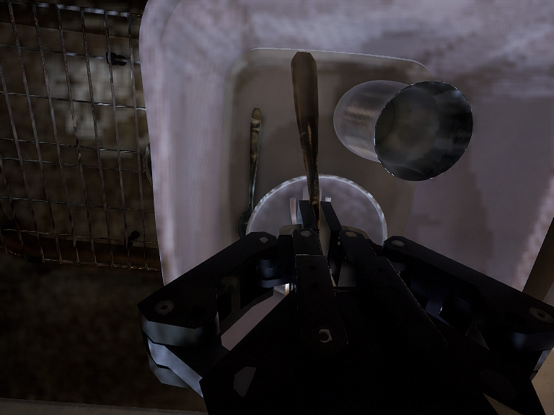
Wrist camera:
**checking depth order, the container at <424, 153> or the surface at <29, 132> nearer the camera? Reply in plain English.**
The container at <424, 153> is closer.

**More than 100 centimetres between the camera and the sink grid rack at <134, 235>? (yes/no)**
no

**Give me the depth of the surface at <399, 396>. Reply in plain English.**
About 7 centimetres.

